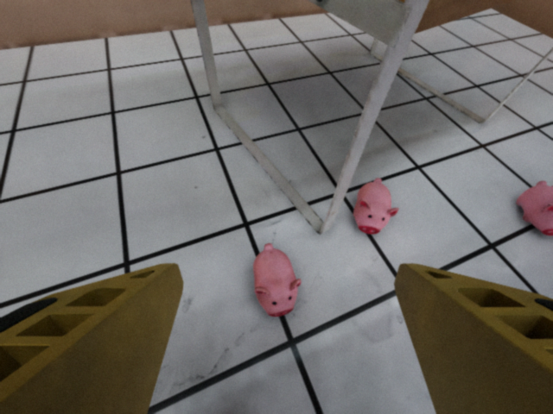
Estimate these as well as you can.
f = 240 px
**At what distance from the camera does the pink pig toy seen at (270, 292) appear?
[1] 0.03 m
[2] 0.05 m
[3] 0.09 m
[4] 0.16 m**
[4] 0.16 m

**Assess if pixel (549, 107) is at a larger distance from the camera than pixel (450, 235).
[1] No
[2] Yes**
[2] Yes

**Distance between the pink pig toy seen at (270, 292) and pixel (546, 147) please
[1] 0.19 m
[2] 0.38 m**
[2] 0.38 m

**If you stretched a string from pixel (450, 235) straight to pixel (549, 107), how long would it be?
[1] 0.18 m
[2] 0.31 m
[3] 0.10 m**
[2] 0.31 m

